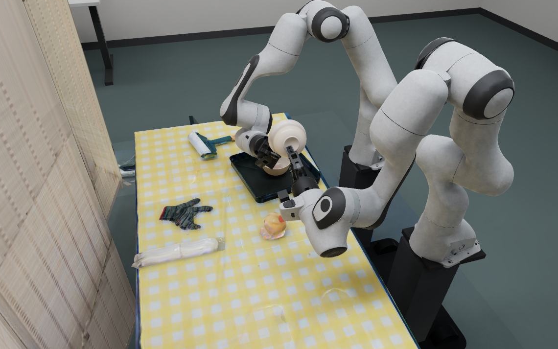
depth at point <151, 320> ... 110 centimeters
farthest of point <278, 163> and the bowl at pixel <284, 134> ... Point <278, 163>
the lint roller at pixel <203, 148> camera depth ... 164 centimeters
the dark grey glove at pixel <181, 215> depth from viewpoint ... 138 centimeters
sensor-to-point <308, 222> distance ... 101 centimeters
